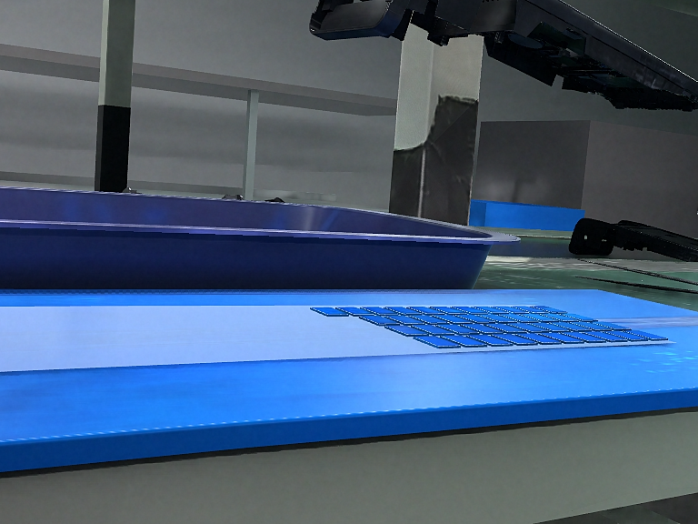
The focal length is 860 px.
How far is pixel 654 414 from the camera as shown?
0.234 meters

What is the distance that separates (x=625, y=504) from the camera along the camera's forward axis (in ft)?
0.764

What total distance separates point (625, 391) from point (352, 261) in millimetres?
161

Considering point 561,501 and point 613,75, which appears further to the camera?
point 613,75

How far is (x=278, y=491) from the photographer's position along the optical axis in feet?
0.588

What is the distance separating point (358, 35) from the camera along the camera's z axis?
39.7cm

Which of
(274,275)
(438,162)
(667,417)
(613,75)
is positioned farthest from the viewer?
(438,162)

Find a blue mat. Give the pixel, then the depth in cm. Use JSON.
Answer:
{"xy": [540, 363], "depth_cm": 23.2}

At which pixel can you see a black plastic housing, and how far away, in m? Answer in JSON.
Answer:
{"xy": [523, 45], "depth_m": 0.490}

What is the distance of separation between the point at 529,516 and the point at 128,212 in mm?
348

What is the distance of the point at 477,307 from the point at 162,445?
18.1 cm

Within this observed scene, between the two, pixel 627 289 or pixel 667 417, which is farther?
pixel 627 289

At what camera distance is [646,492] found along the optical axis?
23.7 centimetres

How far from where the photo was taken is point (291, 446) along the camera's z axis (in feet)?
0.588

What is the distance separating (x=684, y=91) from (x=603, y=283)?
0.389ft

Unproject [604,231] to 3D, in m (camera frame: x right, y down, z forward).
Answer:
(0.305, -0.036, 1.008)

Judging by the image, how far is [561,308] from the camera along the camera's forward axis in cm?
34.0

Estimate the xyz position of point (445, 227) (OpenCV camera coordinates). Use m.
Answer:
(0.049, -0.017, 0.435)

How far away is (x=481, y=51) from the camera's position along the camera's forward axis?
565 mm
